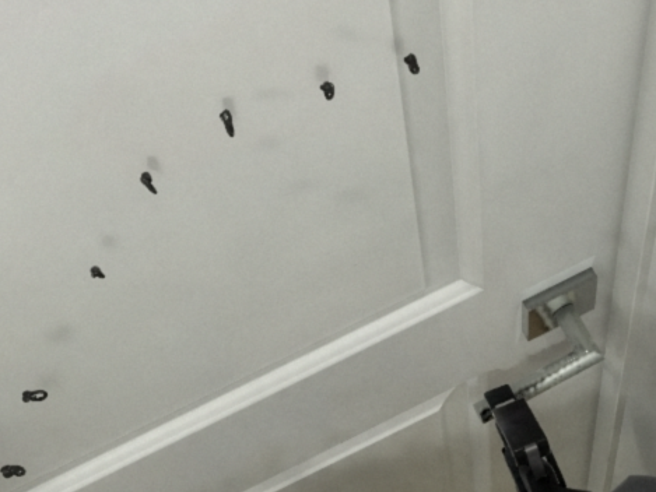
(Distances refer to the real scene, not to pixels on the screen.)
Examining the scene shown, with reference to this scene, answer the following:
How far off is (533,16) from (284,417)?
469 mm

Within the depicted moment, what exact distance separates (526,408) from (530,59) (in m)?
0.334

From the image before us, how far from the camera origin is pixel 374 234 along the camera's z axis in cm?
111.1

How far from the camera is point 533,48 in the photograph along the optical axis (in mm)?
988

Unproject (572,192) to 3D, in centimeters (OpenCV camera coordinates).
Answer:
(17.8, -3.9, 119.3)

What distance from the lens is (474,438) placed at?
1.607m

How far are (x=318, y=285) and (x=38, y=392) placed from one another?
0.405 meters

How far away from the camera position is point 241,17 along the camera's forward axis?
2.733 feet

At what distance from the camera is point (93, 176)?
894 millimetres

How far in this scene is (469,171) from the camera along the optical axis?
3.601 feet

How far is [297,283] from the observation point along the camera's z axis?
112.1cm

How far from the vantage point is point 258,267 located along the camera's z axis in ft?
3.525

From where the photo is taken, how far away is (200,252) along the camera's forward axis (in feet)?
3.350

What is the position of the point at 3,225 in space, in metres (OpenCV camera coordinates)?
(-0.177, -0.011, 0.894)

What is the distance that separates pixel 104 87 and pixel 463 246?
442mm

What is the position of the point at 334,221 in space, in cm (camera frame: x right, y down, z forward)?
(0.5, -1.6, 106.9)

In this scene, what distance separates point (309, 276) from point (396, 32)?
254 mm
